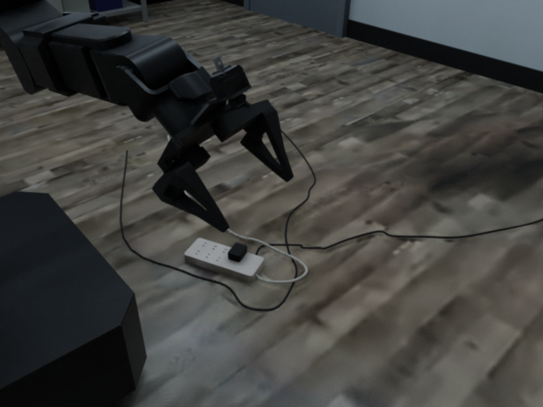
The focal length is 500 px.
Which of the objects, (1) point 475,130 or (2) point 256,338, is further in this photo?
(1) point 475,130

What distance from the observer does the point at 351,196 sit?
5.919 ft

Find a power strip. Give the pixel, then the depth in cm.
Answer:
(225, 262), 145.4 cm

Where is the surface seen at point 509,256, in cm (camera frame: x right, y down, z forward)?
(73.0, 16.3, 154.1)

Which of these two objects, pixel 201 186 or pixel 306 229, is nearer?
pixel 201 186

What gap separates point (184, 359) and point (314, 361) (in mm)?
314

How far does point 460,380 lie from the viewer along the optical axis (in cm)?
117.2

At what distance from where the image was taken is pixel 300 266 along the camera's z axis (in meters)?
1.491

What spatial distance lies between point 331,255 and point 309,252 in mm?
69

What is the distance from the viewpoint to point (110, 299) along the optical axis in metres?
1.022

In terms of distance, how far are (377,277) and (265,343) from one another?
0.405 m

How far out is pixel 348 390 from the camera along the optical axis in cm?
114.5

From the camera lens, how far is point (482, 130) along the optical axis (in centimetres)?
225.4

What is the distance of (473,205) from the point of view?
1765 millimetres

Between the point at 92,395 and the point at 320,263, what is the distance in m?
0.740

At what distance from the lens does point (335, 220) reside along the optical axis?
66.23 inches

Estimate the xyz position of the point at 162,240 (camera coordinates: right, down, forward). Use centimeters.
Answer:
(-34.6, 11.6, 158.3)

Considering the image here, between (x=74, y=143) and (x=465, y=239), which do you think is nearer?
(x=465, y=239)
